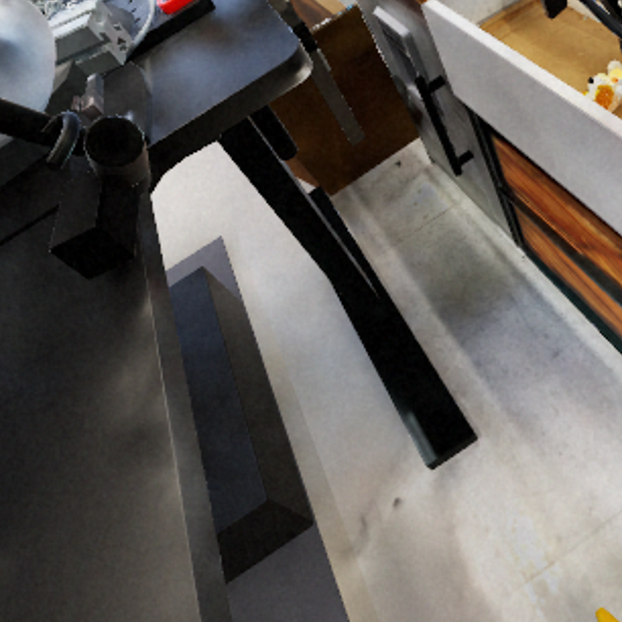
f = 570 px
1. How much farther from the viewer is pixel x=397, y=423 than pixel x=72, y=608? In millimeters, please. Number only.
736
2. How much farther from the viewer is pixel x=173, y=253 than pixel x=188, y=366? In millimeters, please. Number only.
428
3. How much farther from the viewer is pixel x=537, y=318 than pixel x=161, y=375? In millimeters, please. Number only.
661
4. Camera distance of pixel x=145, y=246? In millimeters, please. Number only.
342
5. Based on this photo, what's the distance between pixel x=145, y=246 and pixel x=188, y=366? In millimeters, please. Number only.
727
